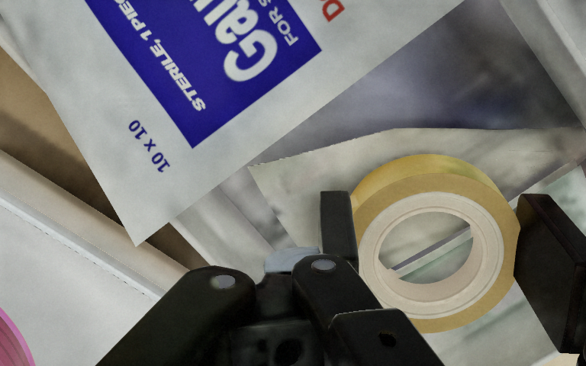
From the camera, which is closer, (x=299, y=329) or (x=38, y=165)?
(x=299, y=329)

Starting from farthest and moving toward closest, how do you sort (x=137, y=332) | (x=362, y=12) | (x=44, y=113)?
1. (x=44, y=113)
2. (x=362, y=12)
3. (x=137, y=332)

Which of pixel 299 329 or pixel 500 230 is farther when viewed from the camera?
pixel 500 230

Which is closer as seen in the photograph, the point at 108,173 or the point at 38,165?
the point at 108,173

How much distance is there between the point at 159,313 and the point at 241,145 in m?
0.042

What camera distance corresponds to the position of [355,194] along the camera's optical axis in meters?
0.165

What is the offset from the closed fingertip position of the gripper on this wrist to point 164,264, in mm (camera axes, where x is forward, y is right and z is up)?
(38, -74, -15)

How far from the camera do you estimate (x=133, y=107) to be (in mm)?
137

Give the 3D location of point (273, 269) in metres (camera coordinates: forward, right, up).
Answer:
(0.130, -0.004, -0.017)

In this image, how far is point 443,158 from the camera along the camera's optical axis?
16.3 centimetres

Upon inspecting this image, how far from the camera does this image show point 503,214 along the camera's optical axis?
0.519 feet

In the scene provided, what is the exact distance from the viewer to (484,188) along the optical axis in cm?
15.6

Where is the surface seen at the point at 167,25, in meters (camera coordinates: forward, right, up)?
(0.132, -0.025, 0.032)

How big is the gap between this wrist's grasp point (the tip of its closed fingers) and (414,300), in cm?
2.0

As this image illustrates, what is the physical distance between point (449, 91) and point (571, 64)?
41 mm

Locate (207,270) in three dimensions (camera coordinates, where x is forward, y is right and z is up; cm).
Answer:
(11.7, -1.5, -1.6)

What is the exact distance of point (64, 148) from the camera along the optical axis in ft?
0.655

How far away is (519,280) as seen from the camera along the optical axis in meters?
0.160

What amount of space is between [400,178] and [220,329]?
0.067 meters

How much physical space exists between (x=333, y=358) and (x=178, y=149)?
0.059 metres

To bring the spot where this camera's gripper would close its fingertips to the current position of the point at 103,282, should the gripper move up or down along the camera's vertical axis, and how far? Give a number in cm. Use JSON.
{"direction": "down", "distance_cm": 2.2}

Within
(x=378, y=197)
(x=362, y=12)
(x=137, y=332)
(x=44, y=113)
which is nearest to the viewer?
(x=137, y=332)

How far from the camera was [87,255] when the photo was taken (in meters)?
0.181

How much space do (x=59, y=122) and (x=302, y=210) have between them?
8.3 cm

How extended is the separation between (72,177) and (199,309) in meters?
0.113

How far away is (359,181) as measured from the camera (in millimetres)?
168

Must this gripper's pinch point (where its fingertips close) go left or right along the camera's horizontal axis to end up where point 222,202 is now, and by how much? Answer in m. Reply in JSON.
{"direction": "left", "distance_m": 0.055}
